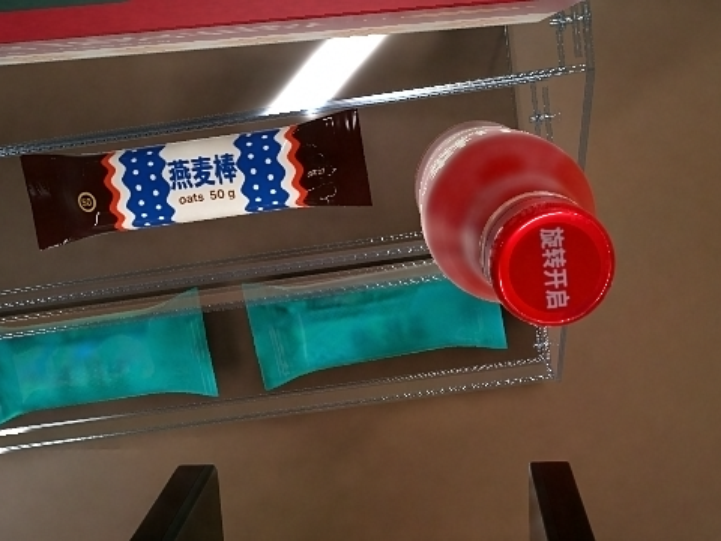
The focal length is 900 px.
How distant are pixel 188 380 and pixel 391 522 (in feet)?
0.443

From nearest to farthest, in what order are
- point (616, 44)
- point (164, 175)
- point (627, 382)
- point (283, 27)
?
point (283, 27) → point (164, 175) → point (616, 44) → point (627, 382)

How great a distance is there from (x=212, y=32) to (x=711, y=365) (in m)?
0.341

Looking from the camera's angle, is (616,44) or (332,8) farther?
(616,44)

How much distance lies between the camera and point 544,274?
196 millimetres

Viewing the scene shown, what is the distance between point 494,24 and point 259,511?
308mm

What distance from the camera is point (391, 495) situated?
48.8cm

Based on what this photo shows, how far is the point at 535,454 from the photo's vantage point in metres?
0.481

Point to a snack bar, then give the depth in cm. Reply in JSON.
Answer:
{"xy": [111, 187], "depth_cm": 36.5}

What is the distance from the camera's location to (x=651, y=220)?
45.4cm

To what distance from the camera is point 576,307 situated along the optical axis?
0.645ft

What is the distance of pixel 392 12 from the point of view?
0.216 m

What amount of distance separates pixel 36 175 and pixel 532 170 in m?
0.225

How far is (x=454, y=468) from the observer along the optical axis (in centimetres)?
48.4

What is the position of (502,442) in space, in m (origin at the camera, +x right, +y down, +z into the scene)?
(0.076, 0.092, 0.480)

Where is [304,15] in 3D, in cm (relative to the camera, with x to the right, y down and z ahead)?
(-1.3, -6.0, 21.4)

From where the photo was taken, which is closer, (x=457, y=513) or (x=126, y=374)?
(x=126, y=374)

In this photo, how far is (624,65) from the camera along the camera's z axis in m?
0.440
